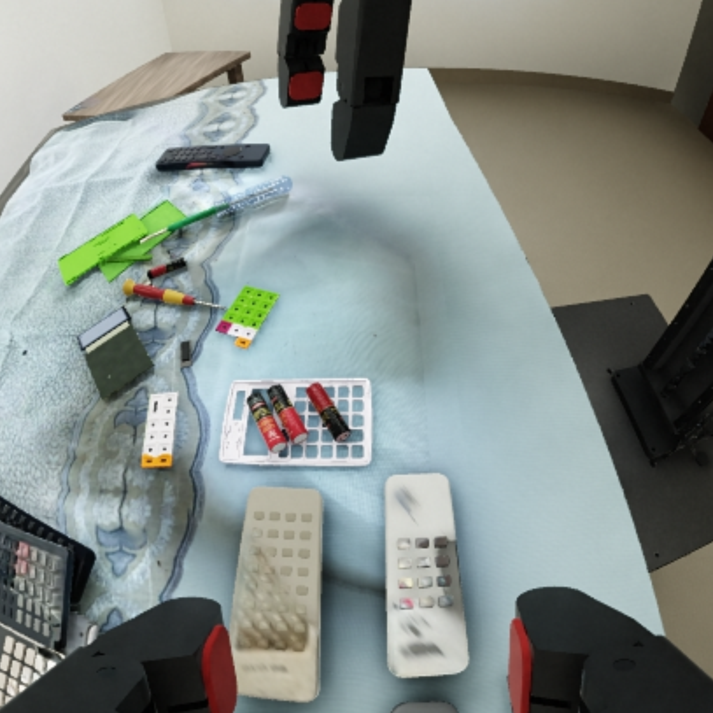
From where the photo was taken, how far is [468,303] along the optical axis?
0.407 m

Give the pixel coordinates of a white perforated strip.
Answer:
(160,451)

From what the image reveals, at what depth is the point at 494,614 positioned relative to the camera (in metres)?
0.257

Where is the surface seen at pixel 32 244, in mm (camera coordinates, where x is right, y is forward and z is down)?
(-438, 503, -145)

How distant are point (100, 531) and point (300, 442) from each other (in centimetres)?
17.3

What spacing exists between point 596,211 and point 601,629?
75.37 inches

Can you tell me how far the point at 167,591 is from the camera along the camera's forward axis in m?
0.273

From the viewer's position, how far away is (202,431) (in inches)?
13.56

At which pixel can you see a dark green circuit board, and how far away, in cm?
[121,356], 38.4 cm

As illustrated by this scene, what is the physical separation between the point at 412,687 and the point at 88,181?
0.729m

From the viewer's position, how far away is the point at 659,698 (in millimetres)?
65

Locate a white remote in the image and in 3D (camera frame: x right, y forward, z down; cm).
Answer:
(423, 635), at (3.6, 23.1, 16.1)

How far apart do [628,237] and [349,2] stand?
1704 mm

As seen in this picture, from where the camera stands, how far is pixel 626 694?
2.77 inches

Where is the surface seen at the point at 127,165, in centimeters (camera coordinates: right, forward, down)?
(-35.1, 59.7, -28.3)

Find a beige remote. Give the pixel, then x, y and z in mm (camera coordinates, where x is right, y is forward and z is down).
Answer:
[282,529], at (-48, 280, 111)

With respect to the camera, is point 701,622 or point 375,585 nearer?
point 375,585

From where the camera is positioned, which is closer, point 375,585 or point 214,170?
point 375,585

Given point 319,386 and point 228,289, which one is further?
point 228,289

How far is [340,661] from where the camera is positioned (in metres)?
0.246

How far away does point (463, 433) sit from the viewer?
1.096 feet

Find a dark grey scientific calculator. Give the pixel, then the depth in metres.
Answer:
(37, 603), 0.238 metres
